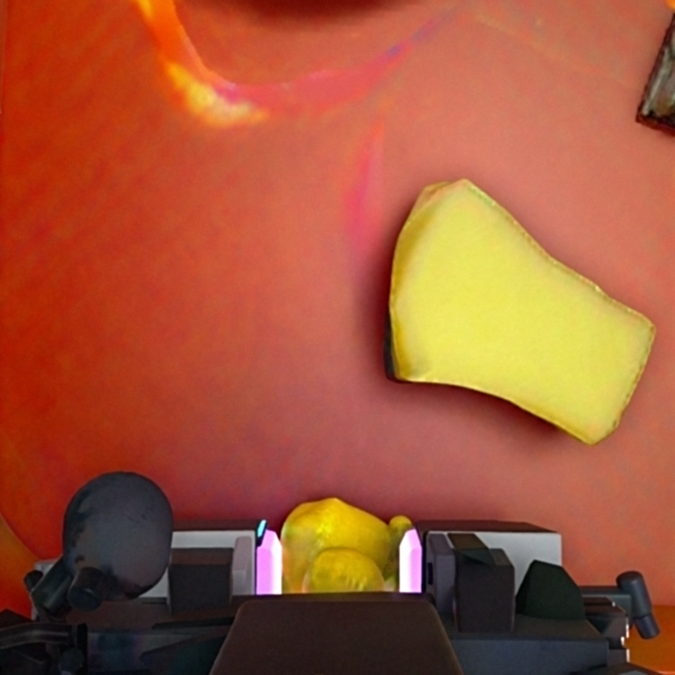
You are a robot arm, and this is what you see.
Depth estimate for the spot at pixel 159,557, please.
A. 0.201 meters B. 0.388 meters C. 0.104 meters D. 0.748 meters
C
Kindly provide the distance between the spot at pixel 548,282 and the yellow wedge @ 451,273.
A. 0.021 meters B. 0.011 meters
A
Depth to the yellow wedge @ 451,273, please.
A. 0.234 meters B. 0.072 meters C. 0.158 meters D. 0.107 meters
C
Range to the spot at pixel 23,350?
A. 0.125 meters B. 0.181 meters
B
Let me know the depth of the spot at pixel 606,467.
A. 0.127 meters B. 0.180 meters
B
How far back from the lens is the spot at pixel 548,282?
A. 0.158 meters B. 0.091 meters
A
